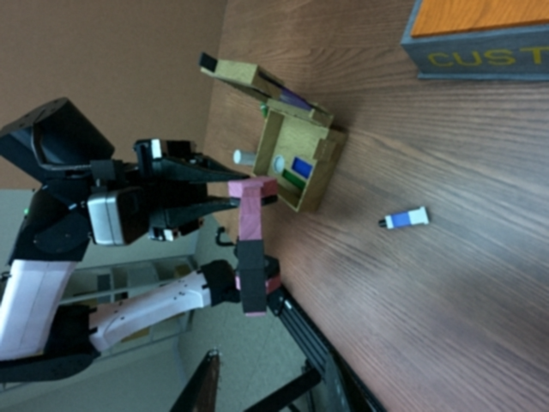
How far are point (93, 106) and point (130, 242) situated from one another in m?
0.749

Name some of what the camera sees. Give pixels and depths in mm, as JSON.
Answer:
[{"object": "paint tube", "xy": [419, 215], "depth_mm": 308}, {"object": "paint box", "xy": [299, 176], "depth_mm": 483}, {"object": "headphones", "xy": [250, 277], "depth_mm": 143}, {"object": "container", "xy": [471, 49], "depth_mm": 223}, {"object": "water pot", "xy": [249, 156], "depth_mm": 610}]

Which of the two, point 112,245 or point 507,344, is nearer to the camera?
point 112,245

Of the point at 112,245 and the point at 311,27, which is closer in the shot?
the point at 112,245

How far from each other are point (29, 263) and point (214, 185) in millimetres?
614

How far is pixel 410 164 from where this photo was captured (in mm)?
326

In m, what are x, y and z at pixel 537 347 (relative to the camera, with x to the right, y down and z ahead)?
(0.262, 0.141, 0.233)

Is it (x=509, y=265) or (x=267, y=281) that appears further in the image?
(x=509, y=265)

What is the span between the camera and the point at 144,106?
77.0cm

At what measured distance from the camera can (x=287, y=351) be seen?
5.447ft

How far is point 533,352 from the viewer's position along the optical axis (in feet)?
0.772

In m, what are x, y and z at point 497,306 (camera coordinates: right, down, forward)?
(0.244, 0.110, 0.256)

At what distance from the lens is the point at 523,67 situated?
0.738 ft

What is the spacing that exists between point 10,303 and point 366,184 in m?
0.498

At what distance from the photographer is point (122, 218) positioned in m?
0.170

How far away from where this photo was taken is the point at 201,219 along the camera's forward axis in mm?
279

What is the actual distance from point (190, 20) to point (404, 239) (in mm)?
880

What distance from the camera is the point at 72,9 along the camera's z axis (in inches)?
23.51
